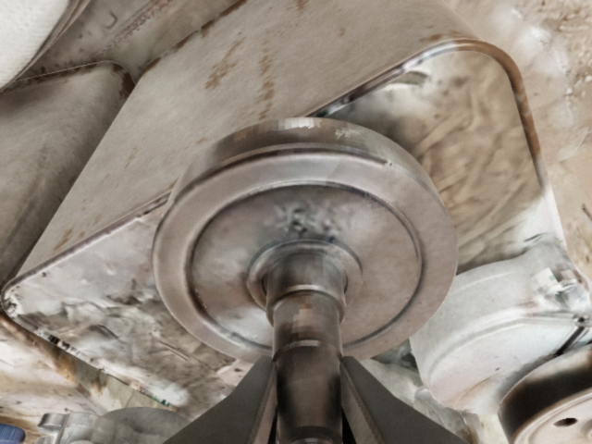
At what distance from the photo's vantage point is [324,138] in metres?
0.118

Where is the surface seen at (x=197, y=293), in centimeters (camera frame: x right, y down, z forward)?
(-3.5, 2.5, 15.1)

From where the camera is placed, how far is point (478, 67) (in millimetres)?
132

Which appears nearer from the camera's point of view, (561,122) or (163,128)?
(163,128)

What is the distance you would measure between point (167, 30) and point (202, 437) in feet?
1.219

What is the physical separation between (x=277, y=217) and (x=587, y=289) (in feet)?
0.420

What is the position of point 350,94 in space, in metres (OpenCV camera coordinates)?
(0.017, -0.040, 0.135)

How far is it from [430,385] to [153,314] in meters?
0.137

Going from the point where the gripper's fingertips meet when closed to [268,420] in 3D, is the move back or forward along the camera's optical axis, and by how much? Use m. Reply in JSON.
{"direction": "back", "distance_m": 0.037}

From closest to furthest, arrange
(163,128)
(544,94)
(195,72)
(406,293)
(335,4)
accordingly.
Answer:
(406,293) < (335,4) < (163,128) < (195,72) < (544,94)

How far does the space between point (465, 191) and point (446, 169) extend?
14 mm

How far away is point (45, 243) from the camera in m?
0.207

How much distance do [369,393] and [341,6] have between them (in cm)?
17.8

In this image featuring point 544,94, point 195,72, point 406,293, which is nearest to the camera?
point 406,293

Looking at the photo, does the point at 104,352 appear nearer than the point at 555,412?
No

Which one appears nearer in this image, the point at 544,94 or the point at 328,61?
the point at 328,61

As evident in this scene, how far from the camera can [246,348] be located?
167 mm

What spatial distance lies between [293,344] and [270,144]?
5.4 centimetres

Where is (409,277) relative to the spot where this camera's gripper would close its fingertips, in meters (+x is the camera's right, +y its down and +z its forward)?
(0.036, -0.027, 0.017)

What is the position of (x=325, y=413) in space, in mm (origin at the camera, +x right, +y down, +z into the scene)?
(7, 45, 101)

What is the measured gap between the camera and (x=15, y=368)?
0.797 ft

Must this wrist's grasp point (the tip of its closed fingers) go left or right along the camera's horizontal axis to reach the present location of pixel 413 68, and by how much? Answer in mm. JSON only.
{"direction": "right", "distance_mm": 32}

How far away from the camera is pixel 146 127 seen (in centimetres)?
25.5

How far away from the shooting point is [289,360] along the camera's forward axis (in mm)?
112

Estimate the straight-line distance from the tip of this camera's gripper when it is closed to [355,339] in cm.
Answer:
4.3

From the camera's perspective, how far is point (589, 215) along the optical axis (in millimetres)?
407

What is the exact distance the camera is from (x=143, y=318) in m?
0.214
